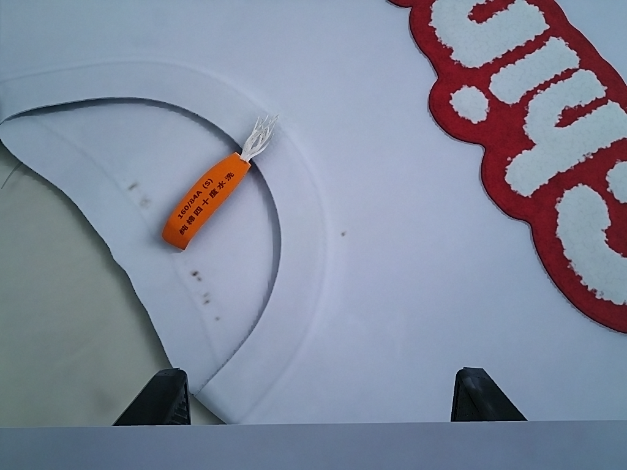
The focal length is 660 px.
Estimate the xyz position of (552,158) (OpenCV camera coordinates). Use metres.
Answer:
(0.108, -0.034, 0.296)

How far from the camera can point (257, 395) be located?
0.893 ft

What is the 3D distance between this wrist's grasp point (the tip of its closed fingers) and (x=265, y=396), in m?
0.127

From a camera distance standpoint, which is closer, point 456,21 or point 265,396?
point 265,396

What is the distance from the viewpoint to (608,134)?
0.298 meters

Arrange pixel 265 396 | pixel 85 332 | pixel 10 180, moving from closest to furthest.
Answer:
pixel 265 396, pixel 85 332, pixel 10 180

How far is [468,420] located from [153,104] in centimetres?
23.8

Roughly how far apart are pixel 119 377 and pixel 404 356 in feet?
0.403

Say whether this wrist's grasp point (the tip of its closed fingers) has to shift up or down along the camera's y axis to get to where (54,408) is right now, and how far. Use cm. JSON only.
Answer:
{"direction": "down", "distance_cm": 3.6}

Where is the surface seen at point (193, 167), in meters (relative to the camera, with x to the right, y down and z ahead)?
(-0.056, -0.032, 0.310)

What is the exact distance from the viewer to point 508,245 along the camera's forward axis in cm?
28.8

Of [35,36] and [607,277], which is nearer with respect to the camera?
[607,277]

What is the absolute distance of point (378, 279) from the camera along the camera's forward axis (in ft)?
0.940

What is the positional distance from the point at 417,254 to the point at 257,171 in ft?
0.273

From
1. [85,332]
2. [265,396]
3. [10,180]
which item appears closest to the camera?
[265,396]

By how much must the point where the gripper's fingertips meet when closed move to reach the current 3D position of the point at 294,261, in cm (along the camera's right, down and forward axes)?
(-1.0, -2.7, 13.7)

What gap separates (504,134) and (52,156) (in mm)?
215

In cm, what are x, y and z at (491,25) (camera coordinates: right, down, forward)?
(8.7, -10.2, 31.9)

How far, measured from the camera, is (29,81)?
1.067 ft

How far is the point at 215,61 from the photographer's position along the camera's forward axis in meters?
0.326

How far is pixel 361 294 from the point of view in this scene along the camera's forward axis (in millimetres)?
284

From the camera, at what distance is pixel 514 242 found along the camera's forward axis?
0.945ft

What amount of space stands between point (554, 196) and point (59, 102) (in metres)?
0.237

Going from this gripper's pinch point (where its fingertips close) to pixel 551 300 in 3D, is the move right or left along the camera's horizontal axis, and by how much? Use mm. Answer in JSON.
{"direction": "right", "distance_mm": 100}

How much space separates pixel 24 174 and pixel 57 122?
0.030 metres

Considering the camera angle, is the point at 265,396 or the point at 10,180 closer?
the point at 265,396

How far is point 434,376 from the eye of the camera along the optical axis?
273 millimetres
